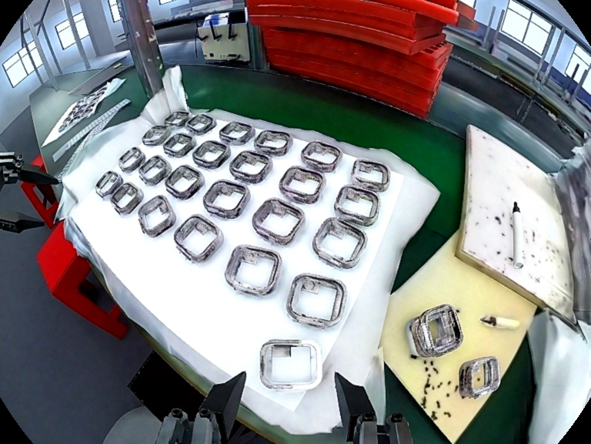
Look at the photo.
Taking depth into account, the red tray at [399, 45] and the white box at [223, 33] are 53.7 cm apart.
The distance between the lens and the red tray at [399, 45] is 28.1 cm.
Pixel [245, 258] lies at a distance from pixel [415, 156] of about 33.4 cm.
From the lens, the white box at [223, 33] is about 53.0 cm away.
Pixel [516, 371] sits 16.4 cm from the camera.
